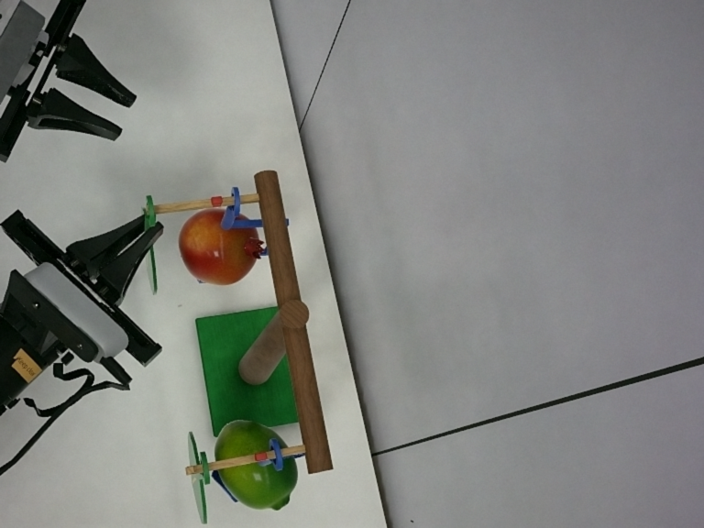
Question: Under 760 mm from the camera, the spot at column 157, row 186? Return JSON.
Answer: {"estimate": false}

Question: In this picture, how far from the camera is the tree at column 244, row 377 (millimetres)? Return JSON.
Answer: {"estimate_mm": 952}

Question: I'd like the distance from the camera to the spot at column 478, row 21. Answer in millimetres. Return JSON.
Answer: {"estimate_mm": 583}

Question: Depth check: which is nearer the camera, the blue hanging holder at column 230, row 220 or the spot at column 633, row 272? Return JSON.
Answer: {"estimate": "spot at column 633, row 272"}

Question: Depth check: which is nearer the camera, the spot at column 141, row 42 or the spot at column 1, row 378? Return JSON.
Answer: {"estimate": "spot at column 1, row 378"}

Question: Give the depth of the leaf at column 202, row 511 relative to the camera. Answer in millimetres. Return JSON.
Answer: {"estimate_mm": 765}

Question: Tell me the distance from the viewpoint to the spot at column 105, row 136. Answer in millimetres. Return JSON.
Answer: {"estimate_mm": 797}

